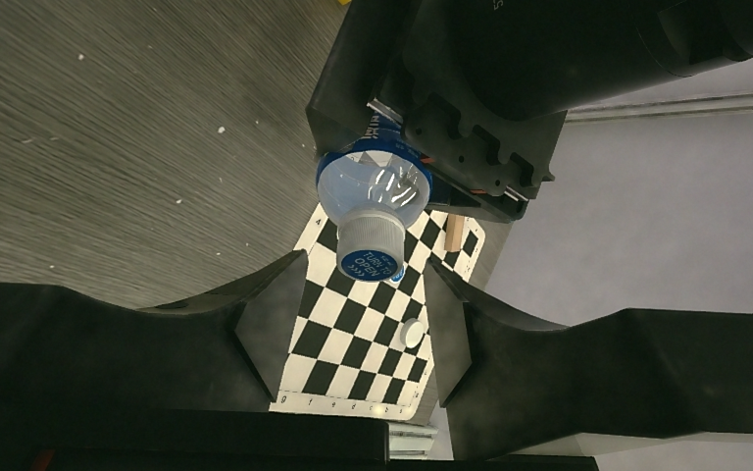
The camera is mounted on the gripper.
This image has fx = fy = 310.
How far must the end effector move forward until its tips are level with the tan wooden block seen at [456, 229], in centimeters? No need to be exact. 21 centimeters
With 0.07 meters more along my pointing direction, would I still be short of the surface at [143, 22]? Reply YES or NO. YES
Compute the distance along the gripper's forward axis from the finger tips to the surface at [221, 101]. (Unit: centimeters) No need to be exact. 14 centimeters
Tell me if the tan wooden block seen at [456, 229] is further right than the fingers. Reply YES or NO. YES
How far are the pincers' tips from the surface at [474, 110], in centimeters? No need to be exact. 7 centimeters
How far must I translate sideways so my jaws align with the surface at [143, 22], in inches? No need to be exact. 6 inches to the left
